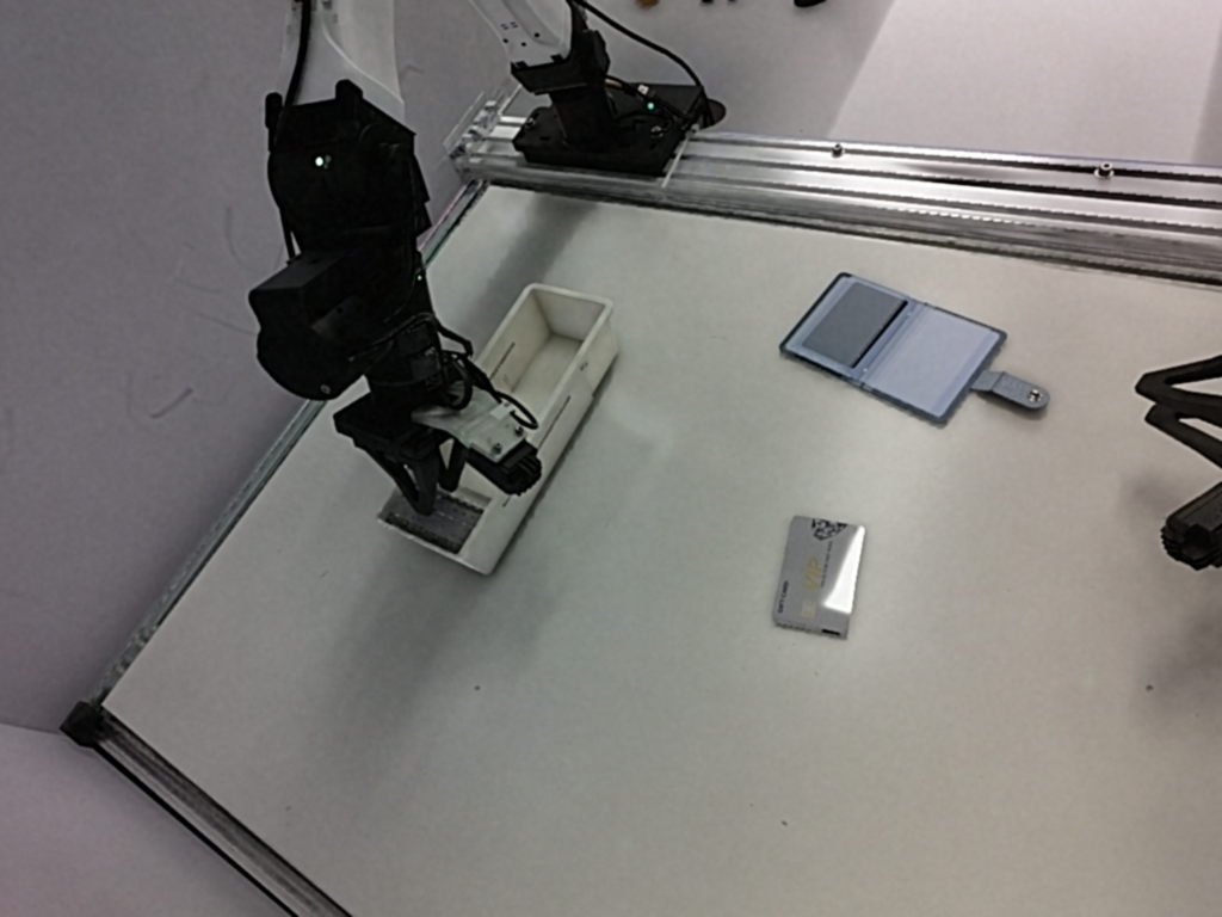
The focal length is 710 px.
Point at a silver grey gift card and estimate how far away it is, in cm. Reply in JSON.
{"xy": [810, 565], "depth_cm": 54.1}
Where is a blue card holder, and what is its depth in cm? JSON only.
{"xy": [829, 332], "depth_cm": 63.3}
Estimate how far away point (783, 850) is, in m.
0.458
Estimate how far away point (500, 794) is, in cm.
52.4
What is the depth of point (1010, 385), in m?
0.562
